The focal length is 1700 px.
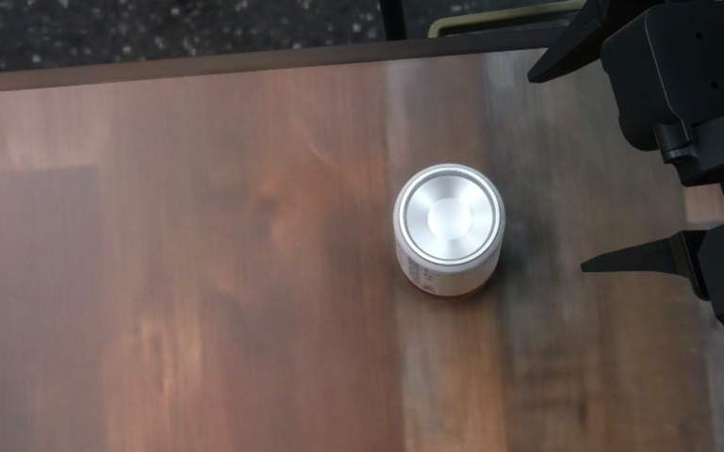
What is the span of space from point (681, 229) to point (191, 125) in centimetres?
26.2

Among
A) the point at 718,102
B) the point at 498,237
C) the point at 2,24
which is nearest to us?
the point at 718,102

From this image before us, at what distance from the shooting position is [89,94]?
90.5 centimetres

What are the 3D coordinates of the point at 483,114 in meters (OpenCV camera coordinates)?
(0.064, -0.059, 0.894)

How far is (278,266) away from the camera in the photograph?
88.1 cm

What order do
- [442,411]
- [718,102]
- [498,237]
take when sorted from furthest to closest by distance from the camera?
[442,411], [498,237], [718,102]

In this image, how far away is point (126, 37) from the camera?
164.4cm

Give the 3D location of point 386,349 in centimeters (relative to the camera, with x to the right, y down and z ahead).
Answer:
(1.2, 6.4, 87.0)

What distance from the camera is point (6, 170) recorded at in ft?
2.946

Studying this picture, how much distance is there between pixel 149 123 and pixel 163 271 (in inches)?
3.16

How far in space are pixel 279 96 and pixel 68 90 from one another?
11.3cm

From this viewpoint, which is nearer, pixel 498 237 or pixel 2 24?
pixel 498 237

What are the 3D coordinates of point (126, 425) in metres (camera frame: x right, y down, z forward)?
(-0.120, 0.102, 0.867)

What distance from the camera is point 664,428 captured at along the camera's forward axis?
85.6 cm

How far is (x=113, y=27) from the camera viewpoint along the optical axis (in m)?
1.647

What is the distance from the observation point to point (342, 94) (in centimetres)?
89.9

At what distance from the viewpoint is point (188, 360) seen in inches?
34.37

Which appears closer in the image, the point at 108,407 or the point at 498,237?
the point at 498,237

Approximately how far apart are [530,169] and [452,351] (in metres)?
0.104

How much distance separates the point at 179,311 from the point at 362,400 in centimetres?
10.6

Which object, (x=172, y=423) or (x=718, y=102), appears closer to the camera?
(x=718, y=102)

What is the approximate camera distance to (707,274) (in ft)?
2.212

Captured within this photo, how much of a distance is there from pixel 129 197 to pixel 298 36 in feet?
2.514
